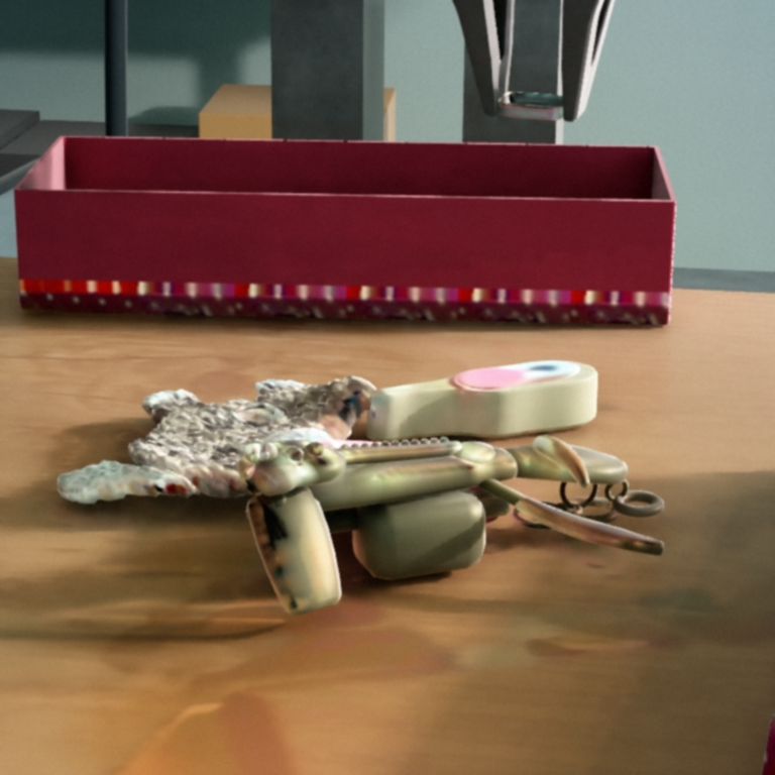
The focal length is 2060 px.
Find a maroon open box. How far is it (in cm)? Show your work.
Location: (363, 248)
Endpoints: (15, 224), (673, 235)
Size in pixels = sqrt((673 - 15)**2 + (235 - 224)**2) = 658 px
Real size ~ 17.5 cm
Distance = focal length * real size / size in pixels = 2060 * 17.5 / 658 = 54.8 cm
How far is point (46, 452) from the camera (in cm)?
46.4
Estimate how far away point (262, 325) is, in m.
0.551
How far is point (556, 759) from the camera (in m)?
0.339
